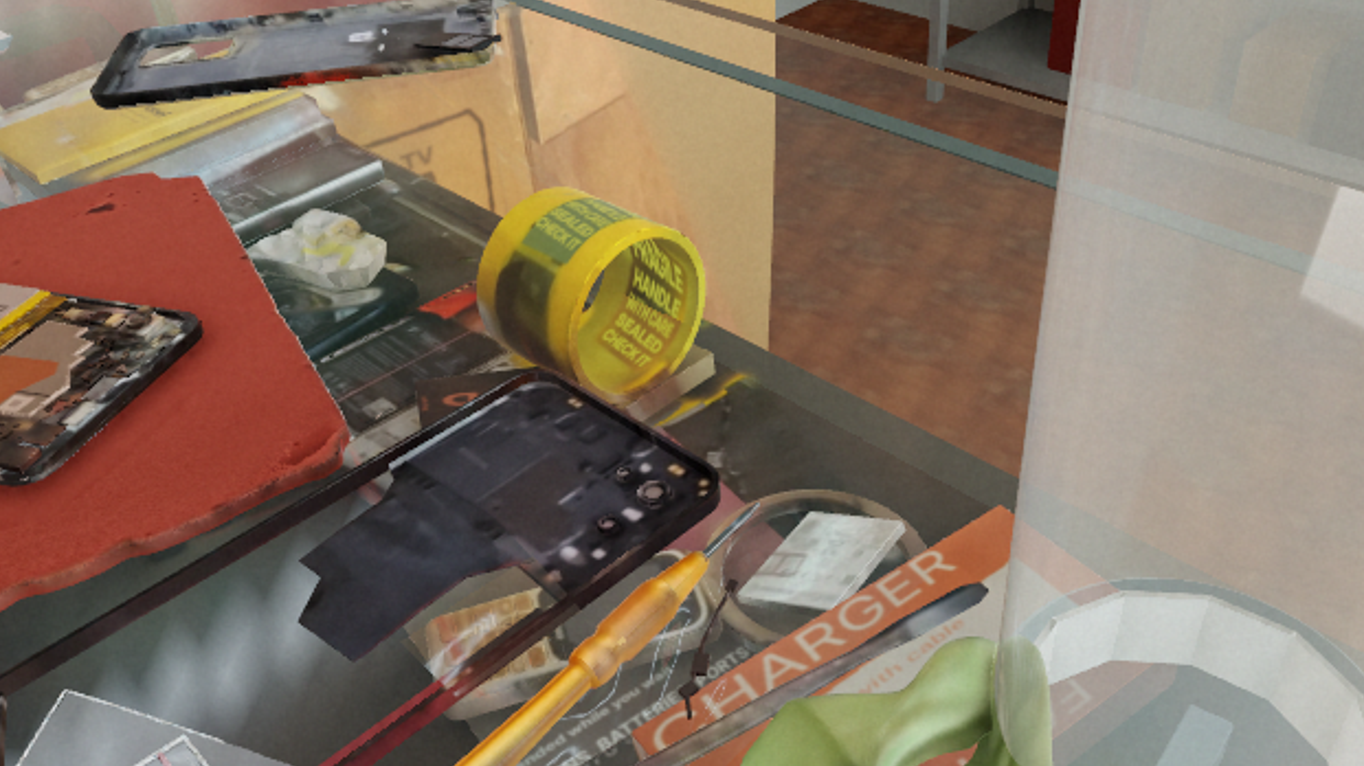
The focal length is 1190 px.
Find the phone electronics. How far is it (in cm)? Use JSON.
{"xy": [56, 367], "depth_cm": 32.2}
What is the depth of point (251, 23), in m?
0.536
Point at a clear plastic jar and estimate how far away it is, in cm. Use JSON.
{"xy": [1288, 273], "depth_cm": 11.3}
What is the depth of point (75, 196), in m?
0.414
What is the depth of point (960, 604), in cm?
25.0
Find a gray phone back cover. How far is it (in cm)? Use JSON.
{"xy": [260, 53], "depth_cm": 51.7}
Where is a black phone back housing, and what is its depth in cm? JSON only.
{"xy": [484, 470], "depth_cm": 29.3}
